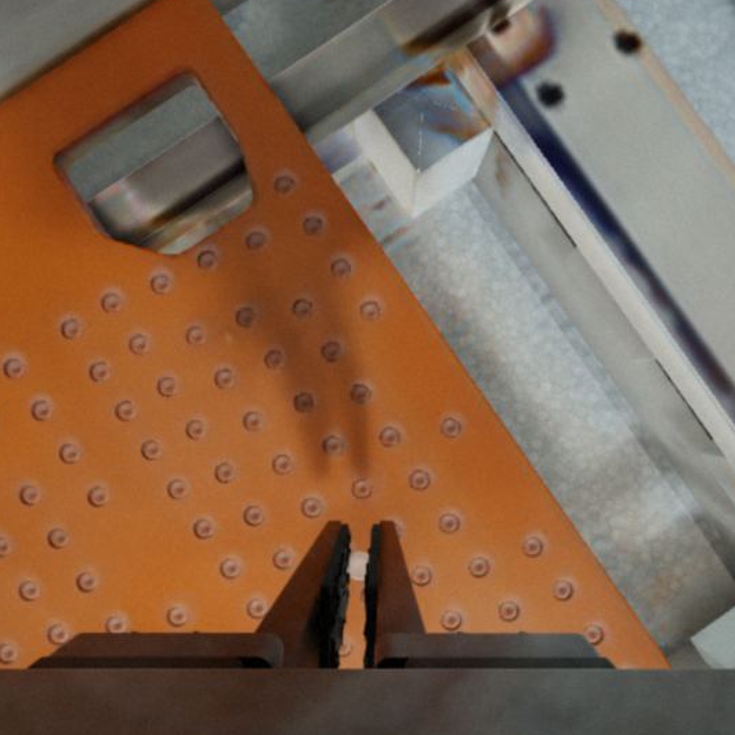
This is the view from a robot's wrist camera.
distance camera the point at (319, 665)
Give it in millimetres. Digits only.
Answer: 99
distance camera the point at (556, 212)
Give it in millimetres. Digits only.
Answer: 234
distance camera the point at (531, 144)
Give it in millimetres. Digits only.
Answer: 219
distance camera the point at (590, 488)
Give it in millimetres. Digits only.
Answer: 323
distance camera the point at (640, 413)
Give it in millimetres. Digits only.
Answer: 316
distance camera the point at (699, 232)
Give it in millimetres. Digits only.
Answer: 213
